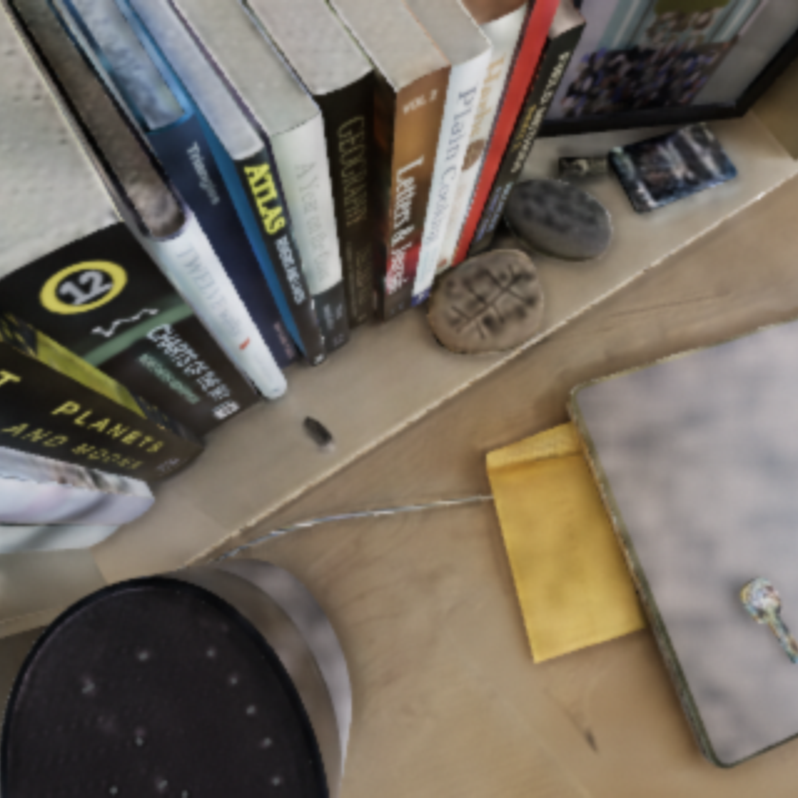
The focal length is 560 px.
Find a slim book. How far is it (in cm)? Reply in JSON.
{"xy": [118, 133], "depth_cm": 18.0}
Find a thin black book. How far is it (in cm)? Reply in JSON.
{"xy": [552, 58], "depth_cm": 22.7}
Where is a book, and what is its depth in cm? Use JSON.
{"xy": [400, 208], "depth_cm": 24.9}
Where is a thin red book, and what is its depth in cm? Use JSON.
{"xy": [534, 11], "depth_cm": 19.7}
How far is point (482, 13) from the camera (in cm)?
19.2
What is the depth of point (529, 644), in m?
0.357
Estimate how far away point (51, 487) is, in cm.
22.9
